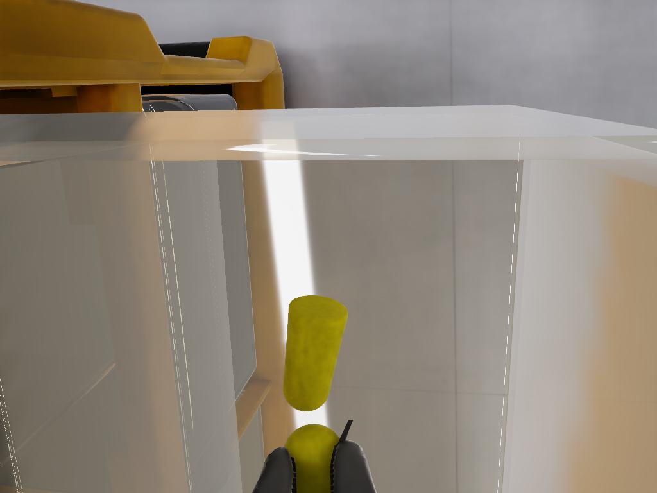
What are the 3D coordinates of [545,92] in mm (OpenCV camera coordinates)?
(81, -57, 218)

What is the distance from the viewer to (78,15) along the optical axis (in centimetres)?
10.3

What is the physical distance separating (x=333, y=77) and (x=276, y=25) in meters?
0.03

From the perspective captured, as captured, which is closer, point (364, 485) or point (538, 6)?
point (364, 485)

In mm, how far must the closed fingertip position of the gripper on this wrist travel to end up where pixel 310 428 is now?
8

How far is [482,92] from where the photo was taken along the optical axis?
0.729 ft

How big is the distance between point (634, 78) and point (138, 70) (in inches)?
6.87

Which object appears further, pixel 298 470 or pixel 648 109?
pixel 648 109

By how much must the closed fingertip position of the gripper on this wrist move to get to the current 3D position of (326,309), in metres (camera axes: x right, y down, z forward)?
(0.002, -0.025, 0.021)

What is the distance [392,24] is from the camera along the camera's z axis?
222mm

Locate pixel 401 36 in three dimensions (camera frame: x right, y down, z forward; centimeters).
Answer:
(2.8, -8.0, 22.3)

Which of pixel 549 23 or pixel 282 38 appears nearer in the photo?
pixel 549 23

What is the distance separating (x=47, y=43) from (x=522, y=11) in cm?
17.3

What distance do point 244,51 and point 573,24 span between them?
4.66 inches

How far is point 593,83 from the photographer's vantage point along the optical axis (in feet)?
0.70

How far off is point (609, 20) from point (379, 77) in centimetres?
8.4

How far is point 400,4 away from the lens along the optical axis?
0.721 ft

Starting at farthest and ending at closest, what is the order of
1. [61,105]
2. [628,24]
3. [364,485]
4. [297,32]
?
[297,32] > [628,24] > [61,105] > [364,485]

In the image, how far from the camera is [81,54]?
10.4 centimetres

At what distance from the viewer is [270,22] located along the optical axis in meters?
0.23

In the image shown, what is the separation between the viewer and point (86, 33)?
0.10 meters

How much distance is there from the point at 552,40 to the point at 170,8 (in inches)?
5.89

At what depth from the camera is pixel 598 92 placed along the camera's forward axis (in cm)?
21.4

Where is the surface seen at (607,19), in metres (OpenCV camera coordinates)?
(0.099, -0.080, 0.207)

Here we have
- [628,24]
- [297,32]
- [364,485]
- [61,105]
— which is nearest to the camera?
[364,485]

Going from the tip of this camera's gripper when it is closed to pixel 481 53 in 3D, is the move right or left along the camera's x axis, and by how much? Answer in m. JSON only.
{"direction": "right", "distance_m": 0.059}
